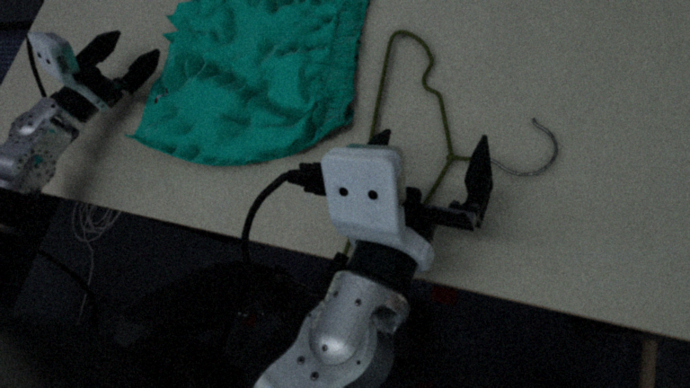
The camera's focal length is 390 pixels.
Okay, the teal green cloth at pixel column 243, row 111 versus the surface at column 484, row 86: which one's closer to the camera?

surface at column 484, row 86

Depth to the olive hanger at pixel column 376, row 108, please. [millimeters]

415

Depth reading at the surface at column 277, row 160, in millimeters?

454

